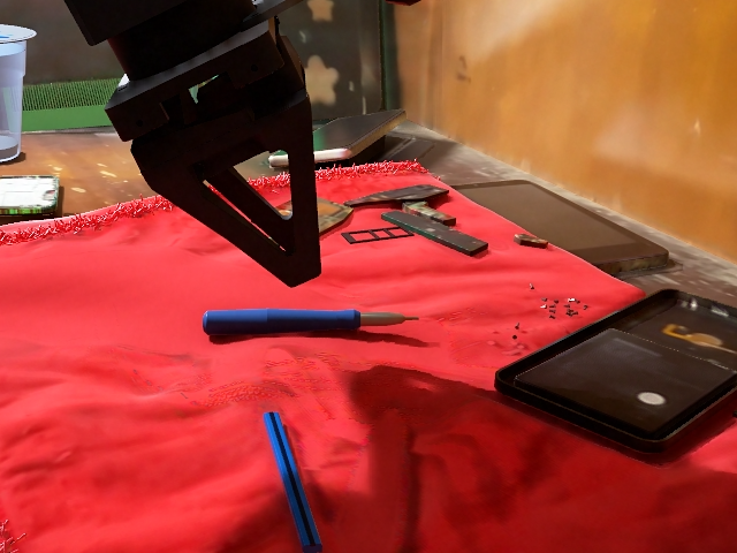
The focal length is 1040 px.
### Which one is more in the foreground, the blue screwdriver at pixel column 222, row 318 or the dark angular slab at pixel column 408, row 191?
The blue screwdriver is the nearer one.

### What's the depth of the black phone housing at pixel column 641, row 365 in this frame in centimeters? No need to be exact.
Roughly 46 cm.

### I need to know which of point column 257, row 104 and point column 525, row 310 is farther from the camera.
Point column 525, row 310, by depth.

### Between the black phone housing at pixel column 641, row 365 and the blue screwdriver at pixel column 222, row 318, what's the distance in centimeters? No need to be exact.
The distance is about 19 cm.

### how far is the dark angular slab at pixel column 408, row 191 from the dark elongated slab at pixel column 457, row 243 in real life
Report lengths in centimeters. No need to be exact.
It's about 8 cm.

